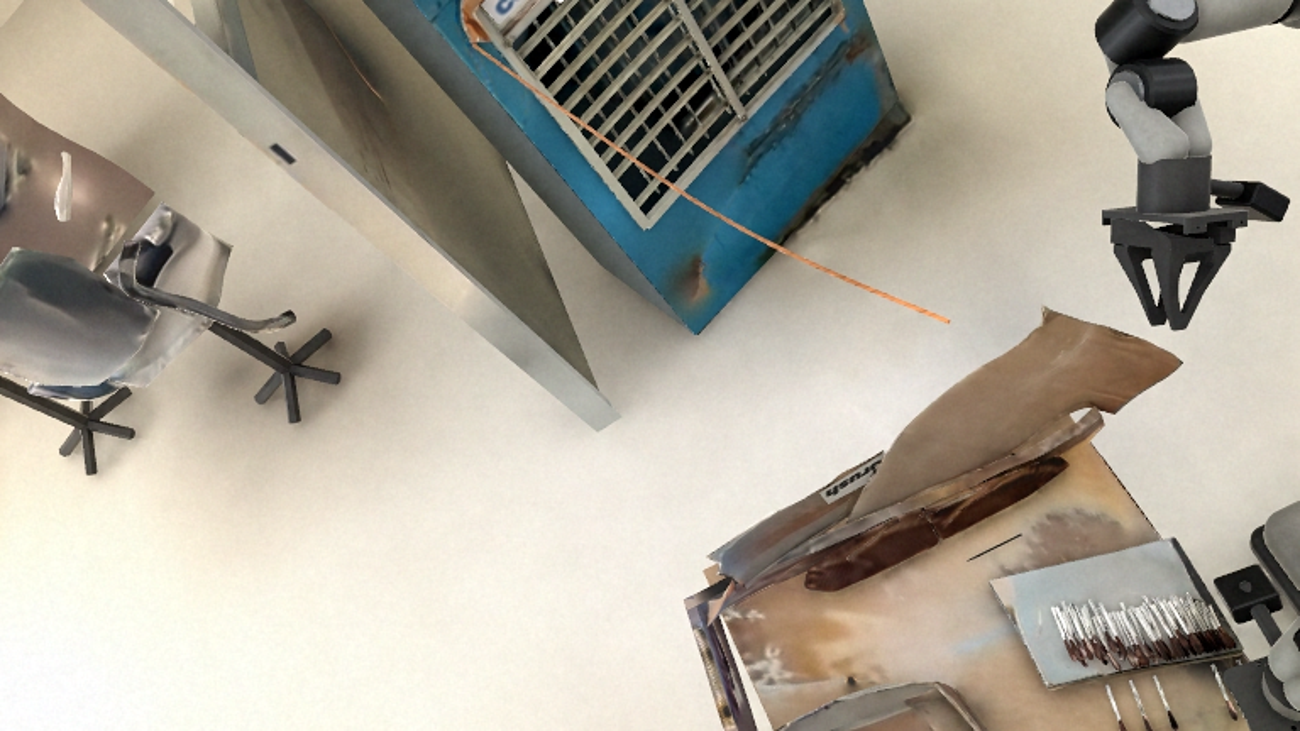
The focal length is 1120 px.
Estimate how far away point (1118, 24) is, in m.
0.934
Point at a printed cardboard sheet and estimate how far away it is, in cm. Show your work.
Location: (762, 549)
Edges: (722, 575), (878, 464)
Size in pixels = sqrt((878 - 722)^2 + (575 - 464)^2) = 191 px
Physical size ≈ 21.6 cm
Distance from the camera = focal length * physical size / size in pixels = 1120 * 21.6 / 191 = 126.7 cm
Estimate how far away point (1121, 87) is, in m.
0.932
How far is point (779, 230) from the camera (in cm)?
241.3
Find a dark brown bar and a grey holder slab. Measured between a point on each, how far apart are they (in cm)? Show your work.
Dark brown bar: pixel (974, 510), depth ≈ 126.6 cm
Grey holder slab: pixel (1118, 576), depth ≈ 118.5 cm
Difference across the image ≈ 14.2 cm
Depth difference = 126.6 - 118.5 = 8.1 cm
Total distance = sqrt(difference across the image^2 + depth difference^2) = sqrt(14.2^2 + 8.1^2) = 16.3 cm
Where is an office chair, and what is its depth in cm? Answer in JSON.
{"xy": [90, 313], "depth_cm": 221.6}
